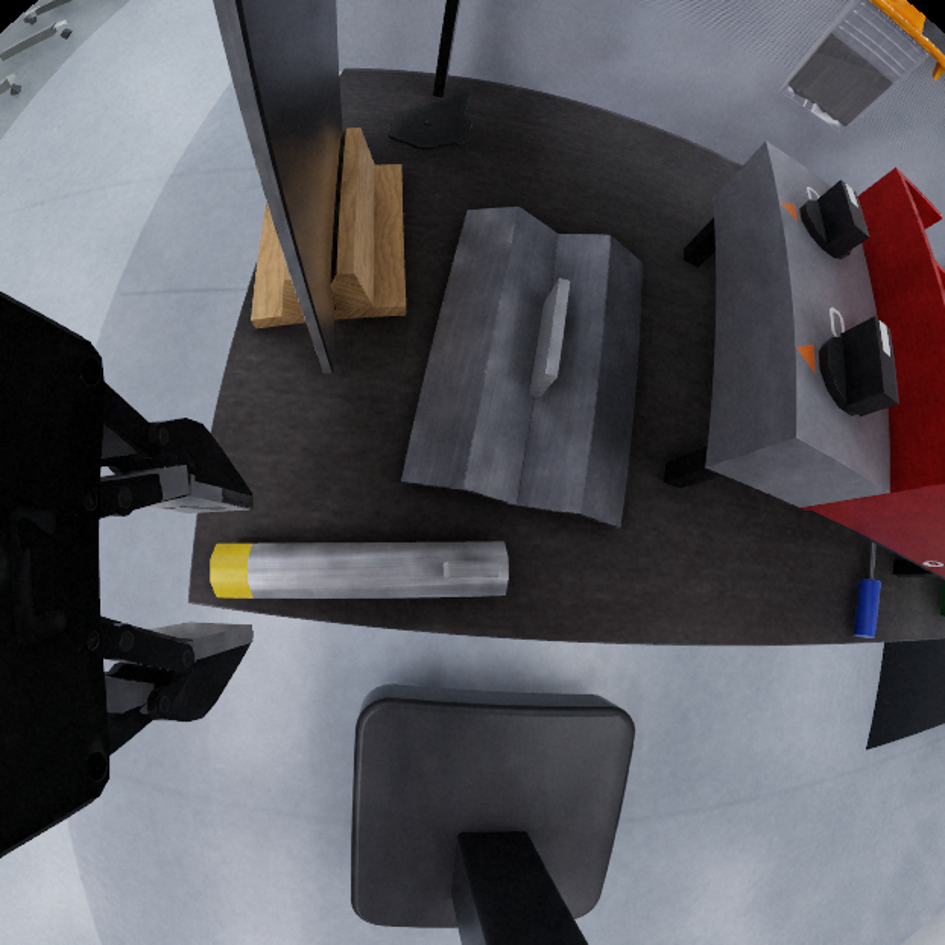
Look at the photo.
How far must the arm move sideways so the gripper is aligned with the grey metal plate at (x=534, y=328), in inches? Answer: Right by 4.7in
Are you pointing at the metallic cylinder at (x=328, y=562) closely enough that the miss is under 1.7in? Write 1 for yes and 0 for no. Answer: 1
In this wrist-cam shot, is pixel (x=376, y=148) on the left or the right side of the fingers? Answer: Right
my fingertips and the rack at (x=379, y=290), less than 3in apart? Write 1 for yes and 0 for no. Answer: 0
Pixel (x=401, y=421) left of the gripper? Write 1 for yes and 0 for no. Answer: 0
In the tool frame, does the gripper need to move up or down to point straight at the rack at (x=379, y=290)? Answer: Up
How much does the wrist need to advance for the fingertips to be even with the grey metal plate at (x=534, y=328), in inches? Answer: About 3.1in
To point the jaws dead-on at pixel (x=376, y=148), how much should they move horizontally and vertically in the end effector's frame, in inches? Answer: Right by 0.9in, up by 10.6in
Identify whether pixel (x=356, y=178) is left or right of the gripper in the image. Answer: Right
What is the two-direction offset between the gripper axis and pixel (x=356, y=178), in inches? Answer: Right by 1.2in, up by 7.5in
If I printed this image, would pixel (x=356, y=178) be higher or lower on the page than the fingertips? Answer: Higher
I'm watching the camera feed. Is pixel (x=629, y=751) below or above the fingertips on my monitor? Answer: Below
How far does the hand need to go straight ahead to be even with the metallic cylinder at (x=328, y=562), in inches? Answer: About 1.7in
